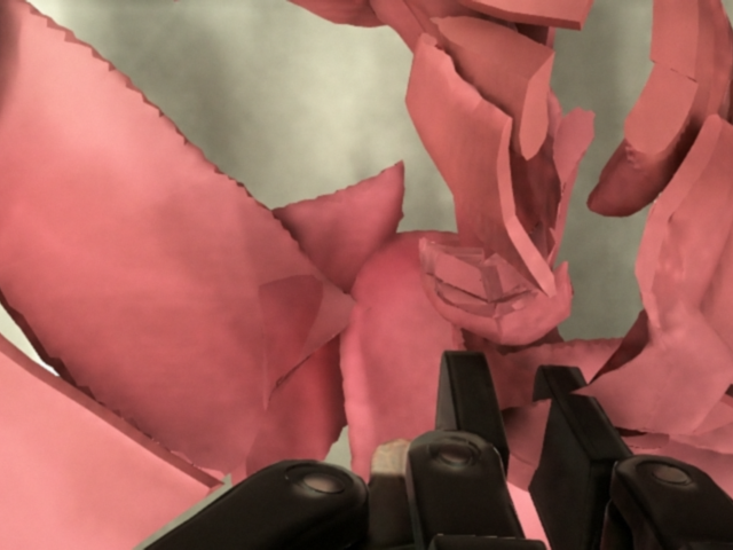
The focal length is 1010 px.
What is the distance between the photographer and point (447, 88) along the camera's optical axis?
138 millimetres

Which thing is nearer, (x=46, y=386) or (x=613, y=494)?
(x=613, y=494)

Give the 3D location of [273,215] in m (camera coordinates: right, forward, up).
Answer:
(-0.019, 0.208, 0.012)

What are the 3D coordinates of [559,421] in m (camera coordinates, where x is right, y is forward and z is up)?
(0.029, 0.152, -0.022)

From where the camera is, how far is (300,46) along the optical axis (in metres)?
0.265

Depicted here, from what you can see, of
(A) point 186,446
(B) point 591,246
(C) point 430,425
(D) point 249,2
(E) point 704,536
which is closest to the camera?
(E) point 704,536

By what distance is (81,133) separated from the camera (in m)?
0.192

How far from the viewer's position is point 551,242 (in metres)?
0.151

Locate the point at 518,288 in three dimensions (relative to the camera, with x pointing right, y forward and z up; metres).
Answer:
(0.023, 0.154, -0.002)

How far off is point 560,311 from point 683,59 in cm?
4.2

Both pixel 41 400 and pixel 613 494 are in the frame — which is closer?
pixel 613 494

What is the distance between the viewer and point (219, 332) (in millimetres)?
195

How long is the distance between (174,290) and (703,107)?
0.329 feet

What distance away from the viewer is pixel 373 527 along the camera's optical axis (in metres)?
0.122

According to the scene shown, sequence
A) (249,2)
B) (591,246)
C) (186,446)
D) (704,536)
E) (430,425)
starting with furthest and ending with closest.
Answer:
(591,246) → (249,2) → (430,425) → (186,446) → (704,536)

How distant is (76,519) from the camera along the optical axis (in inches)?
6.04

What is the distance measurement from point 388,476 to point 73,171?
0.094 meters

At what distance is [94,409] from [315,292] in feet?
0.226

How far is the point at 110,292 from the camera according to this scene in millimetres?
187

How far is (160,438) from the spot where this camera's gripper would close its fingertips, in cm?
6.2

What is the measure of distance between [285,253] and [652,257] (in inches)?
3.33

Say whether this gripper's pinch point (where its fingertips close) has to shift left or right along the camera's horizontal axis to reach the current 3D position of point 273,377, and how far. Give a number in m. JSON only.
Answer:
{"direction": "left", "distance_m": 0.042}

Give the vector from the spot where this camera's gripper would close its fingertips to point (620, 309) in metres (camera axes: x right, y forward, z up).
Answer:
(0.049, 0.121, 0.012)

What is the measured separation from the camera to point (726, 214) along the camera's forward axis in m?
0.167

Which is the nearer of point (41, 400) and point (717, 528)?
point (717, 528)

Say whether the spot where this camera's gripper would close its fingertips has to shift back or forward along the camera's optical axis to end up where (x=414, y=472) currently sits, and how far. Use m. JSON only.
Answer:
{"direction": "back", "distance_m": 0.053}
